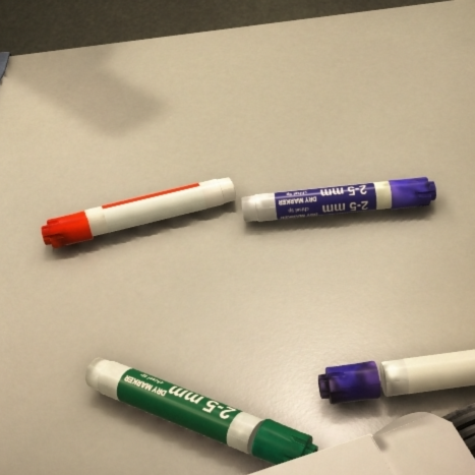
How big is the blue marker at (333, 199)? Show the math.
True size ~ 9.4 cm
Edge pixels: (242, 209), (391, 194)
Size in pixels = sqrt((391 - 242)**2 + (209 - 194)**2) = 150 px
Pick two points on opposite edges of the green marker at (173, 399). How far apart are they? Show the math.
True size ~ 1.7 cm
Edge pixels: (165, 419), (179, 386)
Size in pixels = sqrt((179 - 165)**2 + (419 - 386)**2) = 36 px
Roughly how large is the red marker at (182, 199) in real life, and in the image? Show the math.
True size ~ 9.4 cm
Edge pixels: (88, 223), (234, 187)
Size in pixels = sqrt((234 - 88)**2 + (223 - 187)**2) = 150 px
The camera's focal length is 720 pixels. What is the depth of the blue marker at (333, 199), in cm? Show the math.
Depth = focal length * true size / size in pixels = 720 * 9.4 / 150 = 45.1 cm
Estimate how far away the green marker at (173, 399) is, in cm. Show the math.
Depth = focal length * true size / size in pixels = 720 * 1.7 / 36 = 34.0 cm
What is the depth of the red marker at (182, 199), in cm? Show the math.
Depth = focal length * true size / size in pixels = 720 * 9.4 / 150 = 45.1 cm
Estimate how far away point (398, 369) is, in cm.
35.4
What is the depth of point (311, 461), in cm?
30.8
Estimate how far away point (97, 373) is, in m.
0.365
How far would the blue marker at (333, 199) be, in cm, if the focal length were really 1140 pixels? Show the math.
Depth = focal length * true size / size in pixels = 1140 * 9.4 / 150 = 71.4 cm
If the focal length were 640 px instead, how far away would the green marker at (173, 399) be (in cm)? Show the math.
Depth = focal length * true size / size in pixels = 640 * 1.7 / 36 = 30.2 cm
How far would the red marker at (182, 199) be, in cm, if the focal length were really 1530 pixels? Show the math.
Depth = focal length * true size / size in pixels = 1530 * 9.4 / 150 = 95.9 cm
